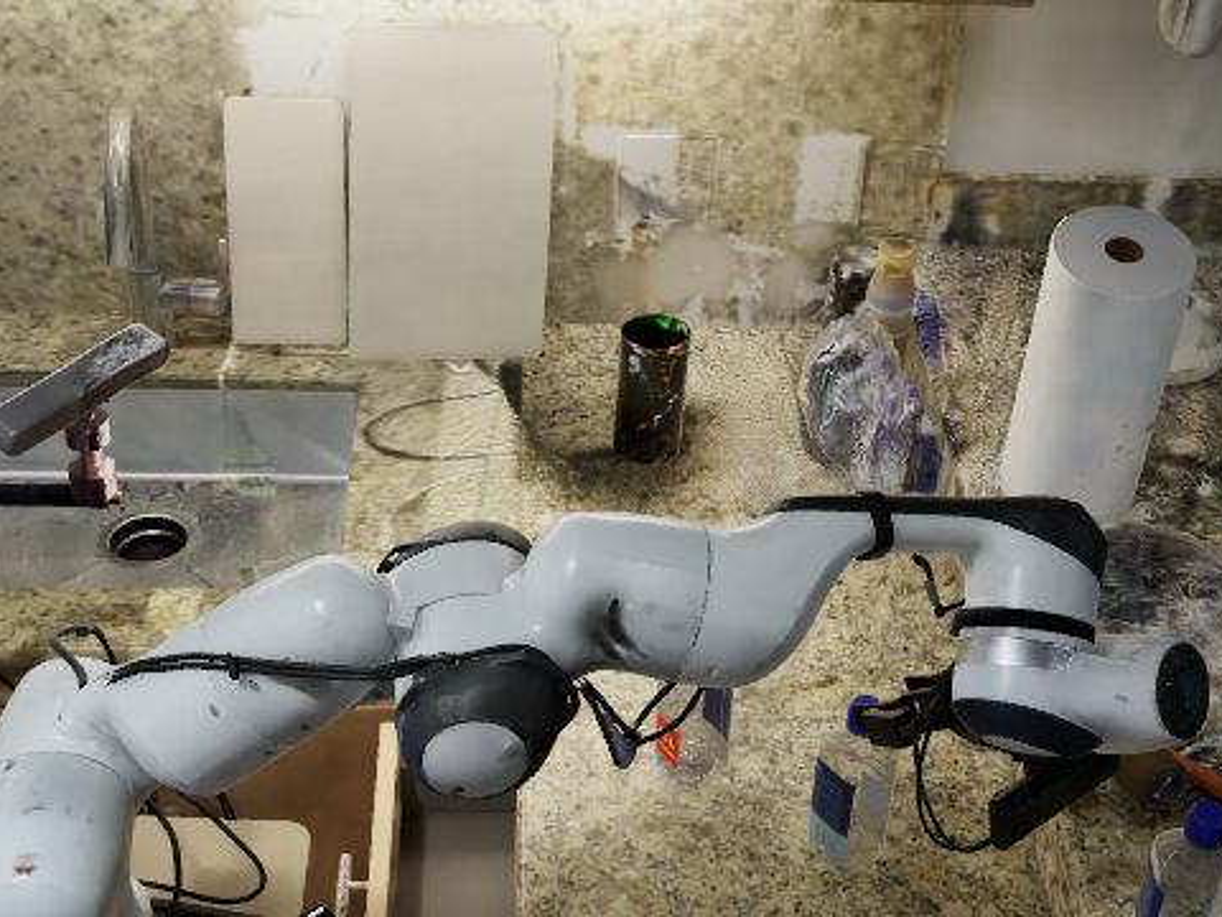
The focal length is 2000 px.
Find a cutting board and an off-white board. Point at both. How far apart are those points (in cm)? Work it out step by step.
Cutting board: pixel (456, 205), depth: about 234.8 cm
Off-white board: pixel (294, 299), depth: about 241.0 cm
Offset across the image: about 23.0 cm
Depth offset = 241.0 - 234.8 = 6.2 cm
Total distance = sqrt(offset across the image^2 + depth offset^2) = sqrt(23.0^2 + 6.2^2) = 23.8 cm
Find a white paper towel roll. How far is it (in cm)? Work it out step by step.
Position in the image: (1134, 322)
Opposite edges: (1028, 342), (1165, 380)
Apparent size = sqrt((1165 - 1028)^2 + (380 - 342)^2) = 142 px
True size: about 13.9 cm
Depth = focal length * true size / apparent size = 2000 * 13.9 / 142 = 195.8 cm
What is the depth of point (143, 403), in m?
2.395
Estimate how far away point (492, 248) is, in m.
2.377
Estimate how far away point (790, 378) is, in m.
2.449
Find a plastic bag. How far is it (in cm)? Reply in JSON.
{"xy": [871, 390], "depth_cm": 216.5}
